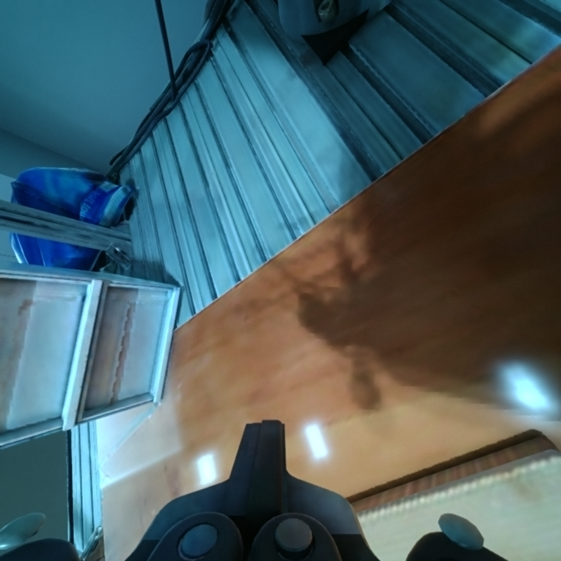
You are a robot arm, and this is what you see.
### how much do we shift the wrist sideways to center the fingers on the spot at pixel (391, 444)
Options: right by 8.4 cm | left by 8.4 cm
right by 8.4 cm

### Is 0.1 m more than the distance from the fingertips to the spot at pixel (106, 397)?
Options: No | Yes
No

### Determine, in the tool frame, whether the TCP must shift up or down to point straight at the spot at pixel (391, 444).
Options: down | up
down

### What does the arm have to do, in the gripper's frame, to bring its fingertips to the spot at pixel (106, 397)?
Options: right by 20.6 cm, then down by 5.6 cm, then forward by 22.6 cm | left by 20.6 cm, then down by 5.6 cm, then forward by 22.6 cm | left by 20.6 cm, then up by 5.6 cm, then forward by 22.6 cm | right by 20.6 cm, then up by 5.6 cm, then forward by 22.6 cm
left by 20.6 cm, then down by 5.6 cm, then forward by 22.6 cm

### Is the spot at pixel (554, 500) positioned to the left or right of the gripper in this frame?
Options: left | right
right

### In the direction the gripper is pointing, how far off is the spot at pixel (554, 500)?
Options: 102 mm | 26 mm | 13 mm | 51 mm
51 mm

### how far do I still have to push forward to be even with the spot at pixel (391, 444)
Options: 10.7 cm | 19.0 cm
10.7 cm

